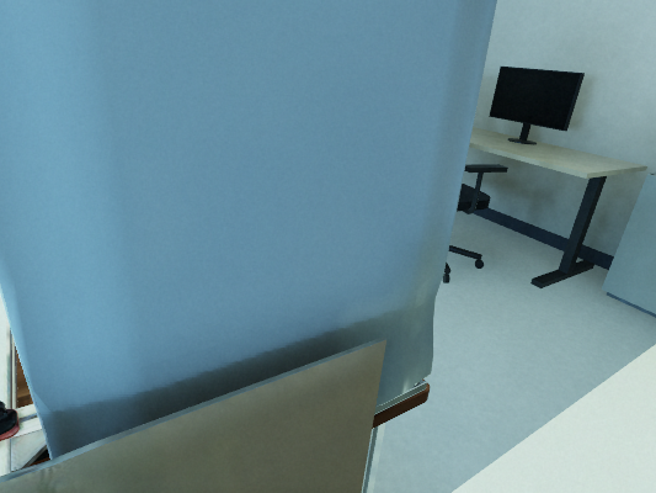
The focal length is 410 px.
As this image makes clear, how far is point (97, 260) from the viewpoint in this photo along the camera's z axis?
0.834 ft

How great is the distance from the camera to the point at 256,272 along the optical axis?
316mm

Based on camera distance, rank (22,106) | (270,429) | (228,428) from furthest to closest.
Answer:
1. (270,429)
2. (228,428)
3. (22,106)

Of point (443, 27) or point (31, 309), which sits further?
point (443, 27)

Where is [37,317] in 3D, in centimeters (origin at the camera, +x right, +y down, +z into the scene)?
(-17.2, 4.2, 25.4)

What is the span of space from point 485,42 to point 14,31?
1.134ft

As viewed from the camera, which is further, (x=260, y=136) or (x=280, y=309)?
(x=280, y=309)

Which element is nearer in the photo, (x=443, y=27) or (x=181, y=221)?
(x=181, y=221)

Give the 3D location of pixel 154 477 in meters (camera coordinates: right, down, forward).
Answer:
(-0.121, 0.161, 0.295)

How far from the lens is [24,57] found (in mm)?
206

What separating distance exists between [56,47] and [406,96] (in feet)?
0.767

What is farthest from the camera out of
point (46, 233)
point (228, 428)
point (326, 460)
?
point (326, 460)

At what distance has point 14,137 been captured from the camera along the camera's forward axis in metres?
0.216

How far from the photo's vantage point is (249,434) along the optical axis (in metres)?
0.330

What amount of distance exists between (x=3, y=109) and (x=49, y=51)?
1.44 inches

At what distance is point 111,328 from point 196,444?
0.105 metres

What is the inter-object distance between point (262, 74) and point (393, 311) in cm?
26.8

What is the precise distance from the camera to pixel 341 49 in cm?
28.6

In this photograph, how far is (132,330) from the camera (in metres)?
0.281

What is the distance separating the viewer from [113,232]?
0.826ft

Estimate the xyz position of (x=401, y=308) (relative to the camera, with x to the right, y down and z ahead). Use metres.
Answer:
(0.080, 0.066, 0.438)

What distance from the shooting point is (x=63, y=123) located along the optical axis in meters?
0.221

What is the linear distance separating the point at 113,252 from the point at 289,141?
0.133 meters
